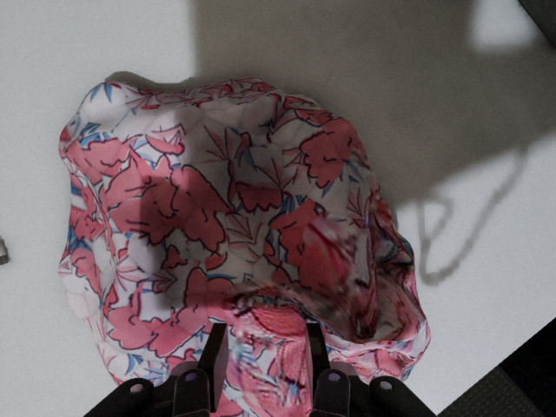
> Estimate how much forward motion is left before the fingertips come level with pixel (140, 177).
Approximately 26 mm
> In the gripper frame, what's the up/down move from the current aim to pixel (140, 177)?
88 mm up
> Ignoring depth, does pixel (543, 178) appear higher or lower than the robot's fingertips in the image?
Higher
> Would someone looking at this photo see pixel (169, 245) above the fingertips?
Yes
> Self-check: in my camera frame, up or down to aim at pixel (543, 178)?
Up
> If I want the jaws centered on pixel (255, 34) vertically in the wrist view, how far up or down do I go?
191 mm up
